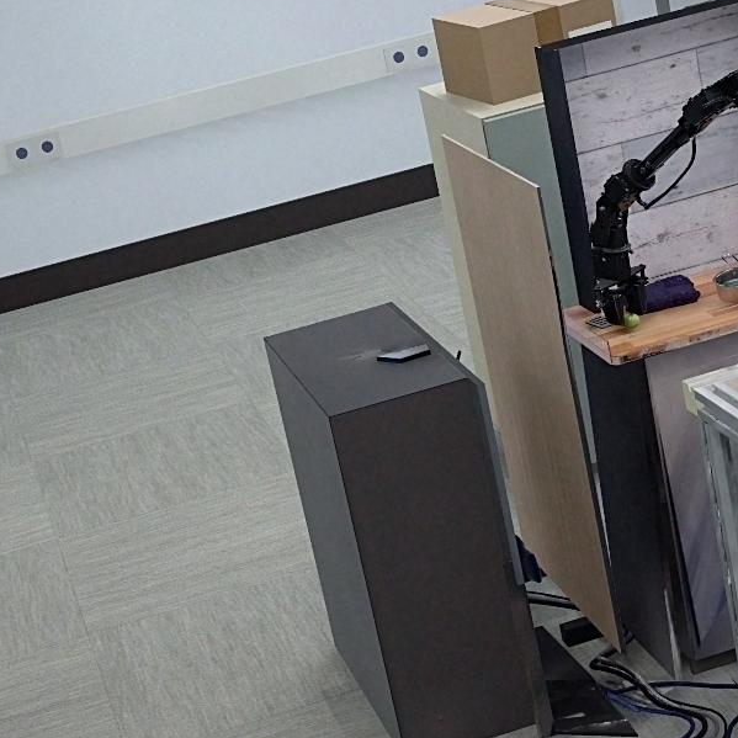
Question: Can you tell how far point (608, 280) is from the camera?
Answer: 294 cm

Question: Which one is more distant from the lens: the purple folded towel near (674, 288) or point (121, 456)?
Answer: Point (121, 456)

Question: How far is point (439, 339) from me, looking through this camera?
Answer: 480 cm

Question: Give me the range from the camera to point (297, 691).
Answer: 327 cm

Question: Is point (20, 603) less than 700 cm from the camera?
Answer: Yep

